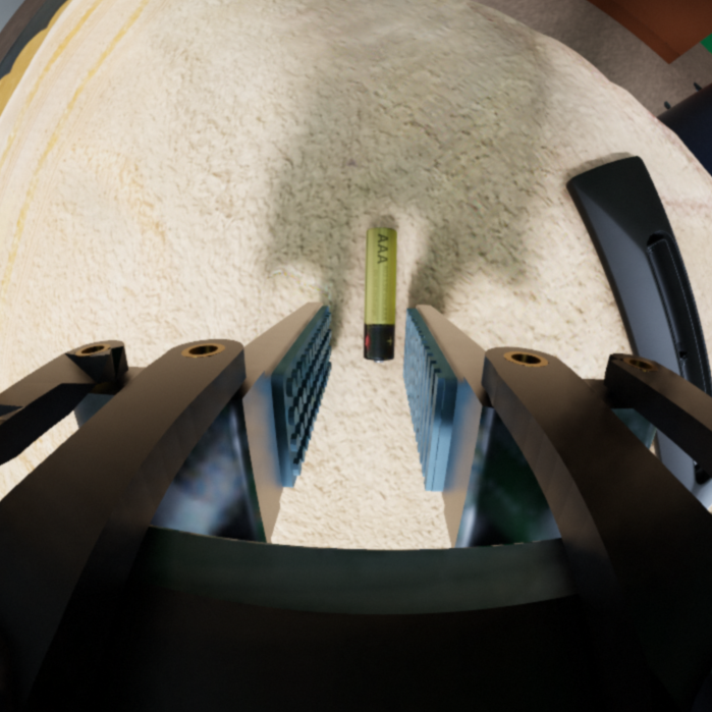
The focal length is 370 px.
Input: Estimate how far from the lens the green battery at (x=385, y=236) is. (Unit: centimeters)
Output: The green battery at (x=385, y=236) sits about 11 centimeters away.
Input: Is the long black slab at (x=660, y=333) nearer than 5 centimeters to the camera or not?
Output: no
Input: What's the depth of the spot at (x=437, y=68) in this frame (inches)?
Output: It's roughly 4 inches from the lens.
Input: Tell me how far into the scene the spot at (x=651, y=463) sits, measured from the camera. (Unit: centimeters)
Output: Roughly 2 centimeters from the viewpoint.
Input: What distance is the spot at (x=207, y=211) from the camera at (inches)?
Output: 5 inches from the camera.
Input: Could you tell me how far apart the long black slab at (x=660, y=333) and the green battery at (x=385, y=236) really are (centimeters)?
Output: Roughly 11 centimeters in a straight line.
